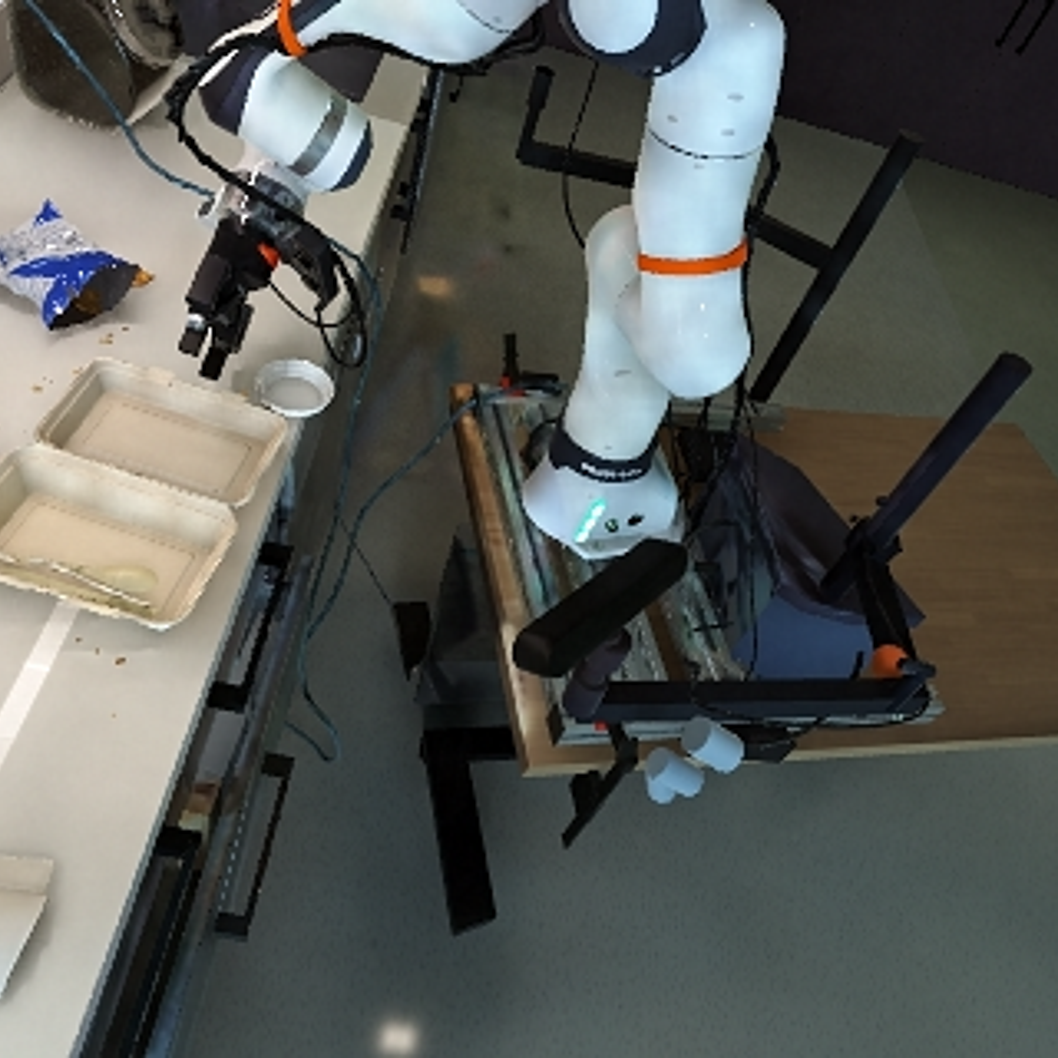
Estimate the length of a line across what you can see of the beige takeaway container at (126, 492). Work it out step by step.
Real size ≈ 22.5 cm
Endpoints: (30, 443), (228, 545)
Size in pixels = √((228 - 30)² + (545 - 443)²) = 223 px
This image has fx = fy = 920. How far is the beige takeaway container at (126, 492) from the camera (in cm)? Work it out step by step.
Distance from the camera = focal length × real size / size in pixels = 920 × 22.5 / 223 = 92.8 cm
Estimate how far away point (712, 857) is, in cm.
181.8
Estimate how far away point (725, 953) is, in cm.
170.0
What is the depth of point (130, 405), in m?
1.032
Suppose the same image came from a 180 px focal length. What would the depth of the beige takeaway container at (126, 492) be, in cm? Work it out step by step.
Distance from the camera = focal length × real size / size in pixels = 180 × 22.5 / 223 = 18.2 cm
